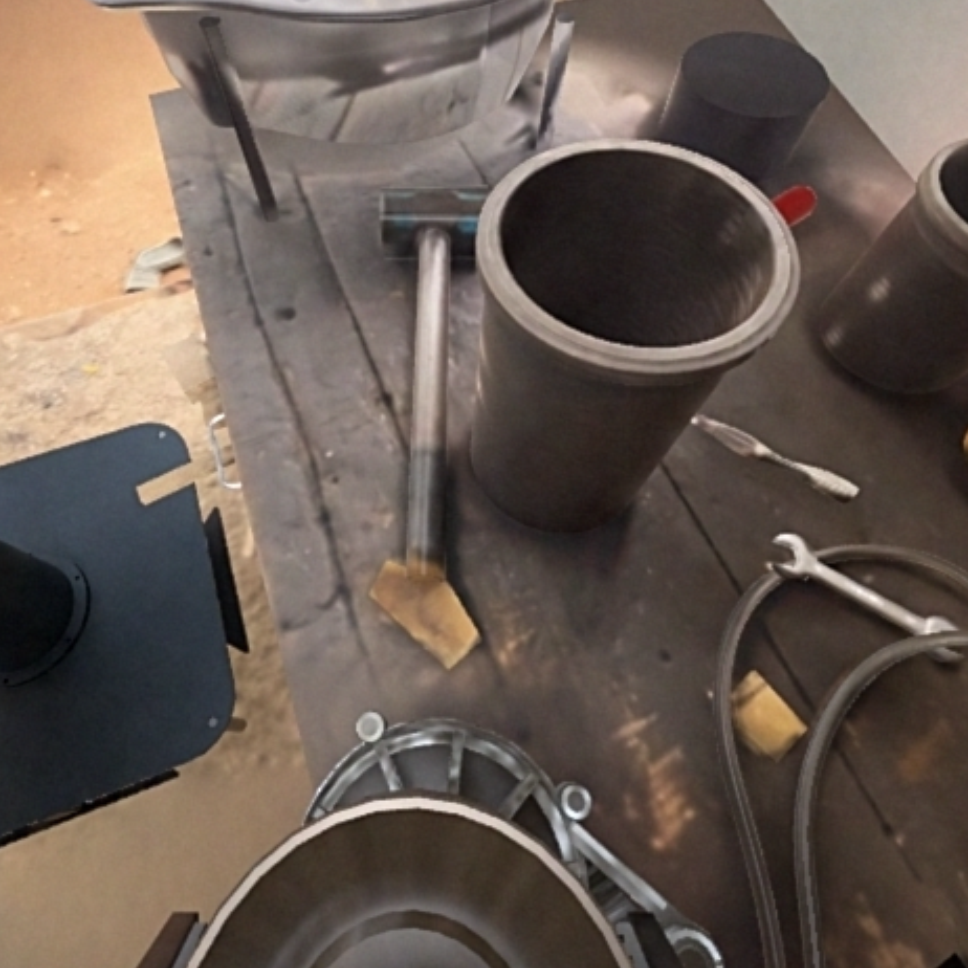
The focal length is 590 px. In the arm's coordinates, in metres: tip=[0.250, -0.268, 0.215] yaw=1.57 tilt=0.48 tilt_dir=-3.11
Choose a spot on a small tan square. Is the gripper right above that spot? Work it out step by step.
Small tan square: at (770, 723)
Spot straight below the gripper: (428, 849)
Gap right in the picture: about 0.177 m
Gap up in the picture: about 0.046 m
Picture right, in the arm's axes = (cos(yaw), sin(yaw)) = (cos(1.57), sin(1.57)) = (0.001, 1.000)
Picture up, in the arm's axes = (-sin(yaw), cos(yaw)) = (-1.000, 0.001)
Move = gap right * picture right + gap up * picture up = 0.177 * (0.001, 1.000) + 0.046 * (-1.000, 0.001) = (-0.046, 0.177) m
Target = tip + move = (0.250, -0.268) + (-0.046, 0.177) = (0.204, -0.091) m
Length of the move = sqrt((-0.046)^2 + 0.177^2) = 0.183 m
Lined up (within 0.02 m)? 0.183 >= 0.02, so no
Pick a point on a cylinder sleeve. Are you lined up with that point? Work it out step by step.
Cylinder sleeve: at (675, 235)
Spot straight below the gripper: (428, 849)
Gap right in the picture: about 0.117 m
Gap up in the picture: about 0.246 m
Picture right, in the arm's axes = (cos(yaw), sin(yaw)) = (cos(1.57), sin(1.57)) = (0.001, 1.000)
Picture up, in the arm's axes = (-sin(yaw), cos(yaw)) = (-1.000, 0.001)
Move = gap right * picture right + gap up * picture up = 0.117 * (0.001, 1.000) + 0.246 * (-1.000, 0.001) = (-0.246, 0.117) m
Target = tip + move = (0.250, -0.268) + (-0.246, 0.117) = (0.004, -0.151) m
Length of the move = sqrt((-0.246)^2 + 0.117^2) = 0.272 m
Lined up (within 0.02 m)? 0.272 >= 0.02, so no
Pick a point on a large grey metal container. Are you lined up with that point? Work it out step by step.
Large grey metal container: at (336, 55)
Spot straight below the gripper: (428, 849)
Gap right in the picture: about -0.056 m
Gap up in the picture: about 0.414 m
Picture right, in the arm's axes = (cos(yaw), sin(yaw)) = (cos(1.57), sin(1.57)) = (0.001, 1.000)
Picture up, in the arm's axes = (-sin(yaw), cos(yaw)) = (-1.000, 0.001)
Move = gap right * picture right + gap up * picture up = -0.056 * (0.001, 1.000) + 0.414 * (-1.000, 0.001) = (-0.414, -0.056) m
Target = tip + move = (0.250, -0.268) + (-0.414, -0.056) = (-0.164, -0.324) m
Length of the move = sqrt((-0.414)^2 + (-0.056)^2) = 0.418 m
Lined up (within 0.02 m)? 0.418 >= 0.02, so no
